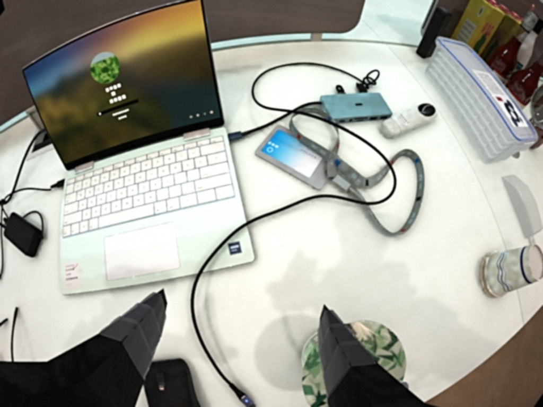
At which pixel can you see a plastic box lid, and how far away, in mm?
(484, 76), 344 mm

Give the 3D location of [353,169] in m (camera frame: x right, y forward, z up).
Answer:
(0.116, 0.339, 0.047)

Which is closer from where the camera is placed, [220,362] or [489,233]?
[220,362]

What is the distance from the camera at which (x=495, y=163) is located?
38.6 cm

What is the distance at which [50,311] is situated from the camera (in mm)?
255

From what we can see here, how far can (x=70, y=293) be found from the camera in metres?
0.263

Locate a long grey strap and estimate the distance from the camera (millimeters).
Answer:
(344,167), 346 millimeters

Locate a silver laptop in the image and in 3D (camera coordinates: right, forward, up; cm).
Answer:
(103, 79), at (-23.7, 26.9, 17.5)

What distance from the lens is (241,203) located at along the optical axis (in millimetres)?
324

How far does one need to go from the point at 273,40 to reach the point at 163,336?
23.88 inches

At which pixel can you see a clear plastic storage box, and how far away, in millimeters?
(446, 84), 417 millimeters

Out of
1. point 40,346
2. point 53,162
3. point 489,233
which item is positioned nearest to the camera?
point 40,346

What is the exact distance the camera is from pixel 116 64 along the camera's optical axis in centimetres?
26.3

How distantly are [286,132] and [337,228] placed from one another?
16.5cm

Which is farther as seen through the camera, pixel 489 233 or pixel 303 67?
pixel 303 67

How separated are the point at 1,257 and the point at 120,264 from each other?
1.070ft

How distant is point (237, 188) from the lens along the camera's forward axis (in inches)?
13.05

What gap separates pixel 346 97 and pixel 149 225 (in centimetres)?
37.5

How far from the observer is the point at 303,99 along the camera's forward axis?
0.415 m

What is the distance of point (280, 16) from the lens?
0.422 meters

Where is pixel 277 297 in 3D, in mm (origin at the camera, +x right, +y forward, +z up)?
(7, 288, -113)
